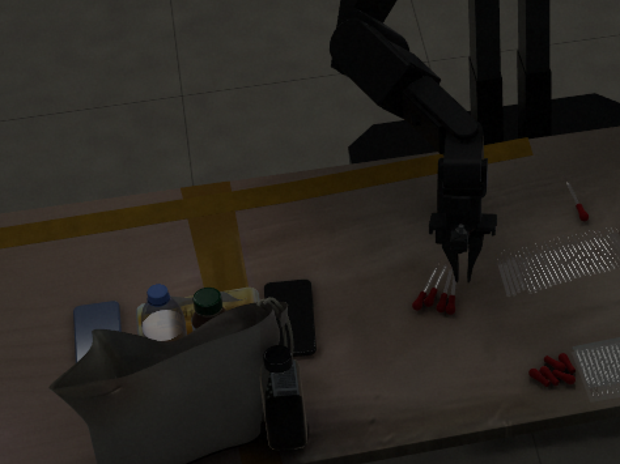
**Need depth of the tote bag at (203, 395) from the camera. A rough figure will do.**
2.8 m

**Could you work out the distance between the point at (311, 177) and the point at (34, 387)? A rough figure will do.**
0.6 m

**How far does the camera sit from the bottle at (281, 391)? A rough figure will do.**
2.8 m

